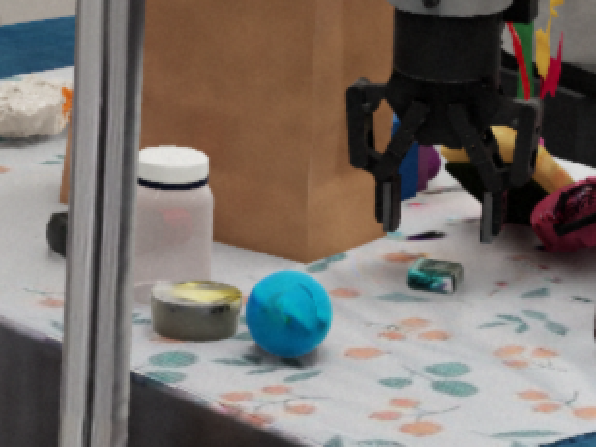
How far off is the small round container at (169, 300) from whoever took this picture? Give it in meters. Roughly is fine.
4.1 metres.
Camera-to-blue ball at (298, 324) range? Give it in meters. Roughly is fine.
4.0 metres.
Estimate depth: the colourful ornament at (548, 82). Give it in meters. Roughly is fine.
4.4 metres.
